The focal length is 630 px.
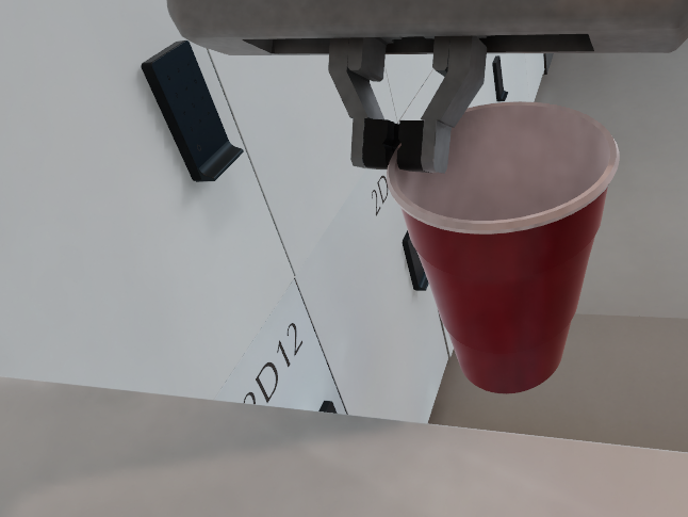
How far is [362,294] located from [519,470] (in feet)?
2.254

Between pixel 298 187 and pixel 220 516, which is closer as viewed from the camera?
pixel 220 516

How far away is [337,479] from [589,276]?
1301 mm

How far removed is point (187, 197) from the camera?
0.547 meters

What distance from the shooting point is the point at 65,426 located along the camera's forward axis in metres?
0.262

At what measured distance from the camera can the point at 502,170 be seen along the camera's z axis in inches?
10.56

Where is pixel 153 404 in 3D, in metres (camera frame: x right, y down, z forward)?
(-0.074, 0.058, 0.259)

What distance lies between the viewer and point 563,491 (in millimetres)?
178

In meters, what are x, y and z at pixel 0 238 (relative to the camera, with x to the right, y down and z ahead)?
(-0.202, -0.012, 0.399)

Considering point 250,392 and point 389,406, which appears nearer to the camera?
point 250,392

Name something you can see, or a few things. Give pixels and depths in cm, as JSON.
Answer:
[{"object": "red cup", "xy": [469, 223], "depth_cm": 19.6}]

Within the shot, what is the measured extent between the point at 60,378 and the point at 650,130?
72.53 inches

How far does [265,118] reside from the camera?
2.135 feet

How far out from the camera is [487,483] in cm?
18.8

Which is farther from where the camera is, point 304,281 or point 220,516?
point 304,281

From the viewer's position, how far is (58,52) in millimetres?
434

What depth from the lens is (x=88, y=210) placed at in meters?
0.457

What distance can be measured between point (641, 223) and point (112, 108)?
1.348m
